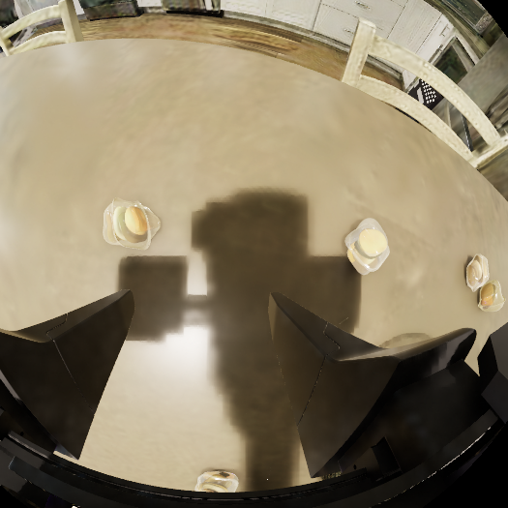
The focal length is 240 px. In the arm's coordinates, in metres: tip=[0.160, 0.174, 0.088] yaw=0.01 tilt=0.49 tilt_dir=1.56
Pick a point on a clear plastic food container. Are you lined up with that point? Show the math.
Clear plastic food container: at (117, 225)
Going straight down, the gripper lands at: (209, 295)
Offset right in the picture ≈ -0.067 m
Offset up in the picture ≈ 0.048 m
Picture right, in the arm's axes = (cos(yaw), sin(yaw)) = (cos(0.01), sin(0.01)) = (1.000, 0.010)
Picture up, in the arm's axes = (-sin(yaw), cos(yaw)) = (-0.010, 1.000)
Move = offset right * picture right + offset up * picture up = -0.067 * (1.000, 0.010) + 0.048 * (-0.010, 1.000) = (-0.067, 0.047) m
Goal = tip + move = (0.160, 0.174) + (-0.067, 0.047) = (0.093, 0.221) m
Length of the move = sqrt((-0.067)^2 + 0.047^2) = 0.082 m
Lined up (within 0.02 m)? 0.082 >= 0.02, so no
